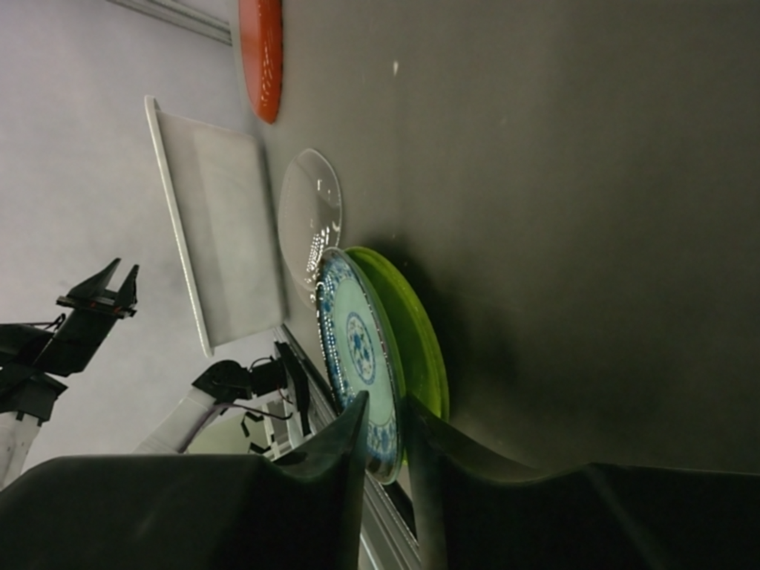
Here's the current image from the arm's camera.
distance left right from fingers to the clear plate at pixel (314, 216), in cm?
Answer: 6.3 centimeters left.
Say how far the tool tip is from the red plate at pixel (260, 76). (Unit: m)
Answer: Around 0.380 meters, I'd say.
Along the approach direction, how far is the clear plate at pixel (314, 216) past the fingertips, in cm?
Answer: About 12.9 centimeters.
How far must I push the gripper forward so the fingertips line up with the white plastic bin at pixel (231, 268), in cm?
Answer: 28.4 centimeters along the approach axis.
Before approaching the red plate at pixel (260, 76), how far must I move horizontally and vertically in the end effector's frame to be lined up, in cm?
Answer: Move the gripper 15.1 centimeters left and 19.6 centimeters up.
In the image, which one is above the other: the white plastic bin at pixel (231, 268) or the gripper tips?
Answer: The white plastic bin at pixel (231, 268) appears above the gripper tips in the image.
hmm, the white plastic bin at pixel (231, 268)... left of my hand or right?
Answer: Easy: left.
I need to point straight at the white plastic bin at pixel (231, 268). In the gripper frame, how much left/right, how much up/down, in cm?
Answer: Shift 27.2 centimeters left and 6.3 centimeters down.
